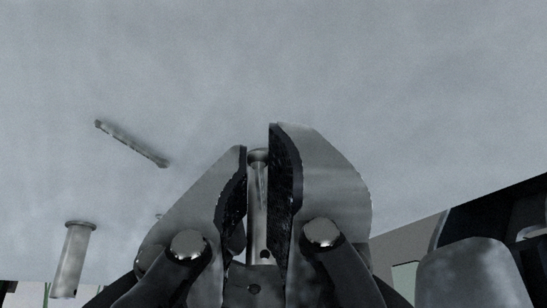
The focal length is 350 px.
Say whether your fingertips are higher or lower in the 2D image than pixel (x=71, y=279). The fingertips are higher in the 2D image.
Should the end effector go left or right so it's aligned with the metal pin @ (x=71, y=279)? Going by the photo, left.
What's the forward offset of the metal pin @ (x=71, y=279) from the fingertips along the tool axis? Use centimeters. Something like 4.9 centimeters.
